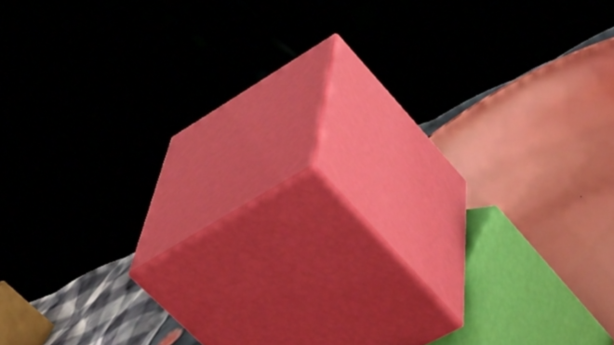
**Question:** What depth does the camera see the spot at pixel (513,324) at?
**Answer:** Approx. 0.307 metres.

**Question:** In this image, which is closer: the spot at pixel (534,261) or the red cube at (309,152)?
**Answer:** The red cube at (309,152).

**Question:** Check: the spot at pixel (464,225) nearer than 0.17 metres to camera? Write 1 for yes and 0 for no.
**Answer:** 0

